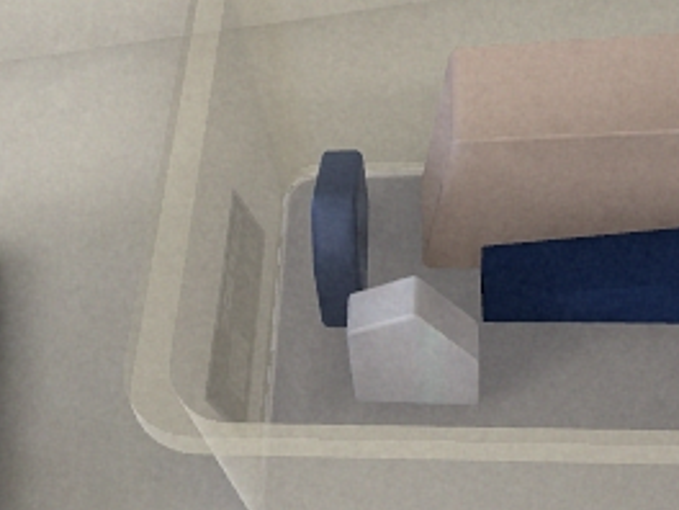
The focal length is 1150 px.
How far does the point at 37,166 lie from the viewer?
0.50 metres

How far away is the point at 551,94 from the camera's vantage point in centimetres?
39.1

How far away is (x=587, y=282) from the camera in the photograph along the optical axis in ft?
1.35

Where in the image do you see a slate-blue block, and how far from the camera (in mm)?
(340, 220), 388 mm

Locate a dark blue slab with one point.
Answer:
(667, 264)

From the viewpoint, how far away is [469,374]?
391mm

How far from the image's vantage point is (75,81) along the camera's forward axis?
0.53 meters

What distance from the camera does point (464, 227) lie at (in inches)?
16.58
